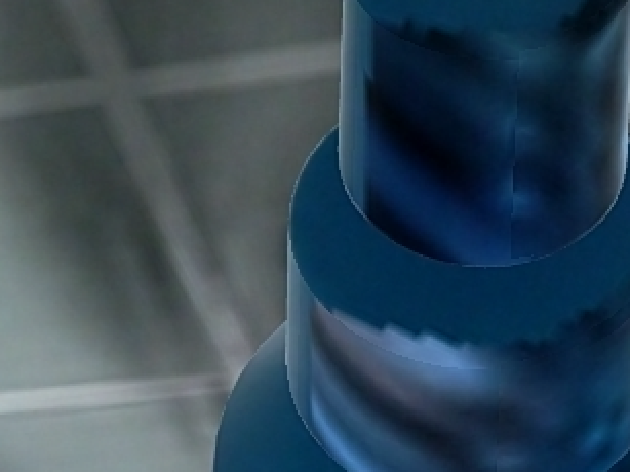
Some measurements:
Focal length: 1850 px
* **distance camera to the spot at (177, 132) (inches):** 5.9
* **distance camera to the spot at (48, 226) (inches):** 6.3
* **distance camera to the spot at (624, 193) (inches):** 4.9
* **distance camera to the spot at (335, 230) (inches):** 4.9
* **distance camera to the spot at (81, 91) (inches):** 5.7
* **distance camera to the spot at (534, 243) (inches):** 4.5
